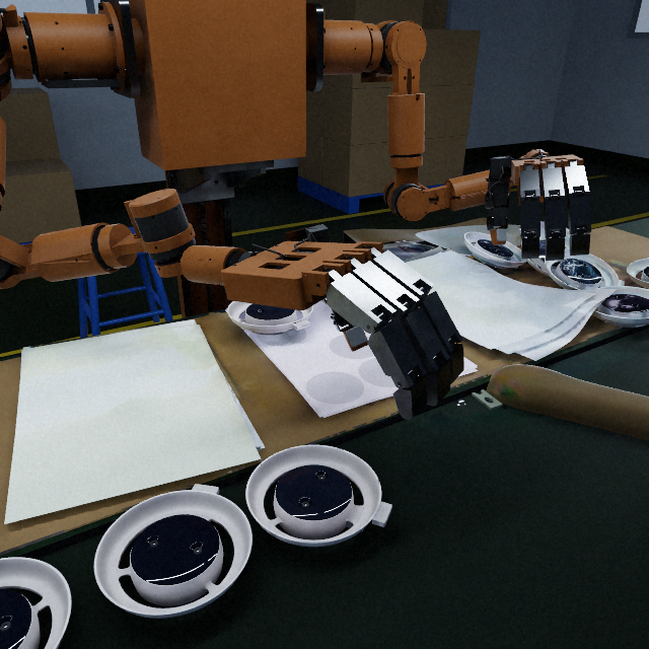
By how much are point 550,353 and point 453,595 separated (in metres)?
0.488

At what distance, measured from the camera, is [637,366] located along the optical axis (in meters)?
0.918

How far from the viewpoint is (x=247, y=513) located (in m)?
0.624

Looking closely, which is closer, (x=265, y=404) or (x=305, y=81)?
(x=265, y=404)

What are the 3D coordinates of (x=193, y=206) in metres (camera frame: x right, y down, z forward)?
(-0.320, -0.288, 1.366)

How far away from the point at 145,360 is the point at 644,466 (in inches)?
27.73

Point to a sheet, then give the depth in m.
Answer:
(160, 393), 0.782 m

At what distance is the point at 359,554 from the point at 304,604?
80 millimetres

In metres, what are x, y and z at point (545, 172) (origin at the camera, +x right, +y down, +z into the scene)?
(0.385, -0.265, 0.980)

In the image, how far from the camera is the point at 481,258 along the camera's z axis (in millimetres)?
1219

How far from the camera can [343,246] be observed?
0.650m

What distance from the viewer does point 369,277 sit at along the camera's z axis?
577 millimetres

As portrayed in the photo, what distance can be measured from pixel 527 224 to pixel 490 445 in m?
0.419

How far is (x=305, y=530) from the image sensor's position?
22.96 inches

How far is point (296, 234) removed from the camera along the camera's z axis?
72.1cm

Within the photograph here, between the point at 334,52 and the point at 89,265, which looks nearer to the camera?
the point at 89,265

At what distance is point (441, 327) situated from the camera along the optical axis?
59.3cm
